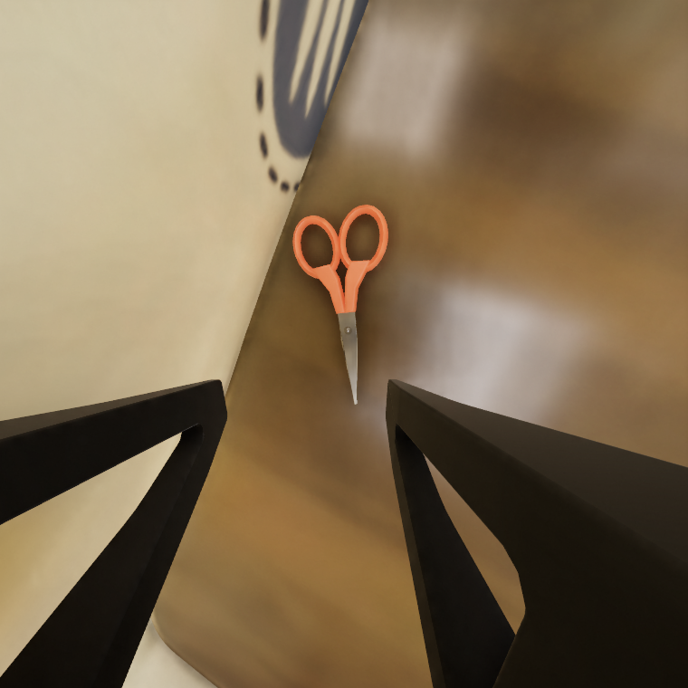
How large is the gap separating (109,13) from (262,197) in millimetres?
71

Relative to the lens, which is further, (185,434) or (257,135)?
(257,135)

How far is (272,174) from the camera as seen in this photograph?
119 millimetres

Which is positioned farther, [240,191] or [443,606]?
[240,191]

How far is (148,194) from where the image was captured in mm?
67

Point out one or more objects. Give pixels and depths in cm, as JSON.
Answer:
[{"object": "orange scissors", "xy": [330, 277], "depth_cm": 13.3}]

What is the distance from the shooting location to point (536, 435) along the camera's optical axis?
0.107 ft

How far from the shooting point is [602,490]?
2.1cm

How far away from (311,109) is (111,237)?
106 millimetres

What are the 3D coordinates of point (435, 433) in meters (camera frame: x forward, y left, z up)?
(0.045, -0.015, -0.014)

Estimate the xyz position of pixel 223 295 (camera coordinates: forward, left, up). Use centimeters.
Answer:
(11.8, 5.3, 2.1)

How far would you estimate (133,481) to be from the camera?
8.8 centimetres

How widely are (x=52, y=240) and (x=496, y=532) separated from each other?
0.081 meters

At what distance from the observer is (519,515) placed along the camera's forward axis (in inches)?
1.00

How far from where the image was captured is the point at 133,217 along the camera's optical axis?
0.212 feet

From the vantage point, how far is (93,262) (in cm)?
5.7

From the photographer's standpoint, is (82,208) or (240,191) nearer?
(82,208)

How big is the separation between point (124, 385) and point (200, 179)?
0.064 metres
